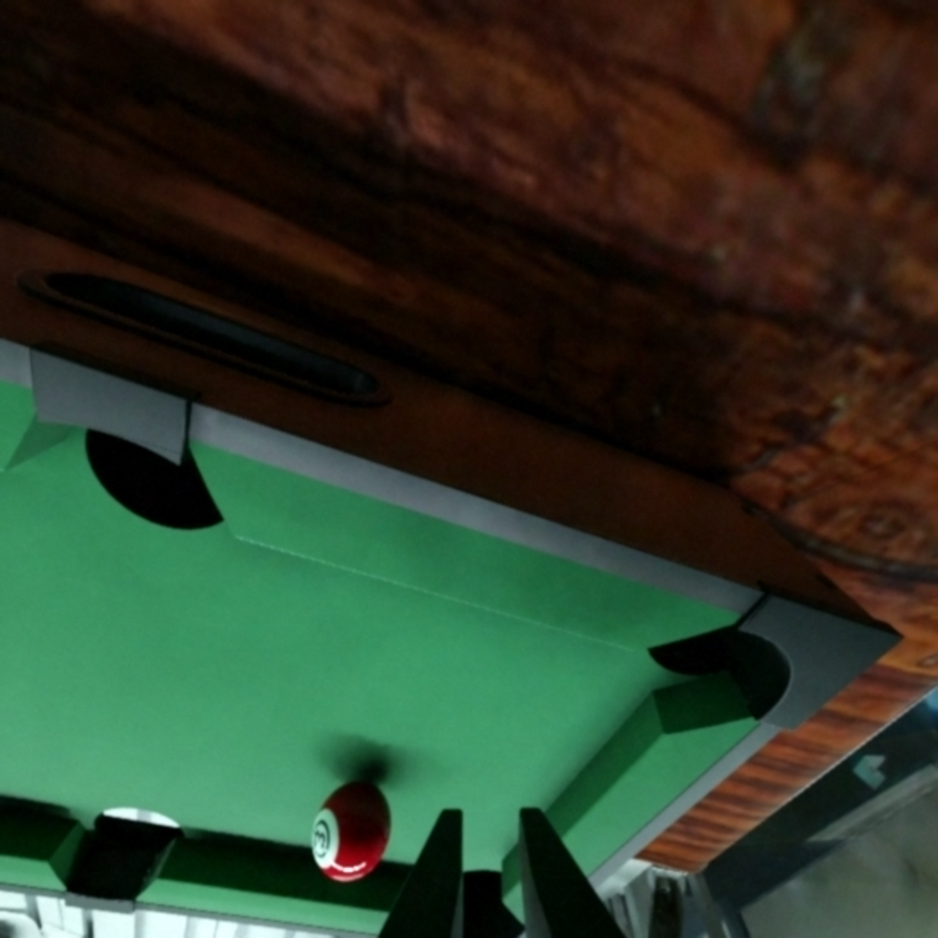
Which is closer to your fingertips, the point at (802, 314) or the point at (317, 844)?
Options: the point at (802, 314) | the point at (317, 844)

the point at (317, 844)

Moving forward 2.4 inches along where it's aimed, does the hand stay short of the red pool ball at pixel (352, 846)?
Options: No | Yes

No

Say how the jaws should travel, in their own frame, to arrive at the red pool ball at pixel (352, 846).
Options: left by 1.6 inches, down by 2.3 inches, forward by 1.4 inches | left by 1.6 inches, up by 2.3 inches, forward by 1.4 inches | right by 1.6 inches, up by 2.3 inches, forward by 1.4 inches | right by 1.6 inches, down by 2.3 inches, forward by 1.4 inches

left by 1.6 inches, down by 2.3 inches, forward by 1.4 inches

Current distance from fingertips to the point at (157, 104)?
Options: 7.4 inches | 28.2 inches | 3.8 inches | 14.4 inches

7.4 inches

